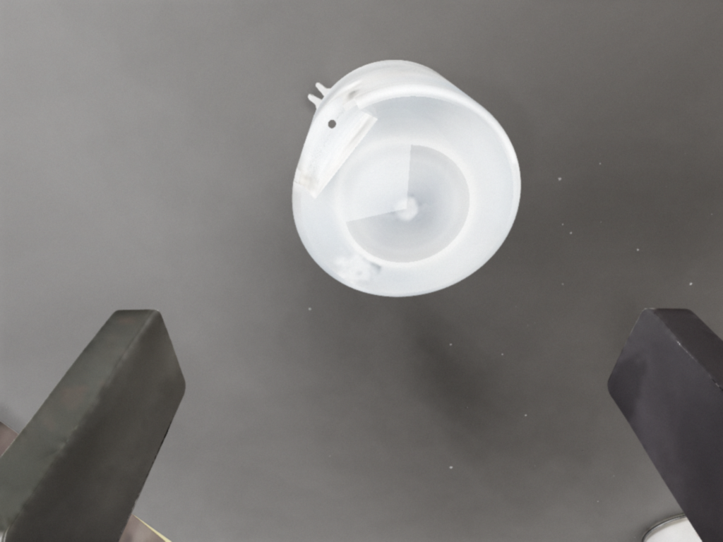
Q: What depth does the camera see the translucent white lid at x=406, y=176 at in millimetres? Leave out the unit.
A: 99
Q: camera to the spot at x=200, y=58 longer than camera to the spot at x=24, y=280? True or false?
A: false
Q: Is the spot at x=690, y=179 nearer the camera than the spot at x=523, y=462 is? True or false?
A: true
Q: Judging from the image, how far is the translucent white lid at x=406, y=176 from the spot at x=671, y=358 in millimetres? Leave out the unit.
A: 63
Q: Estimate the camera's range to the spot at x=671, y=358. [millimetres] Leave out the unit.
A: 64
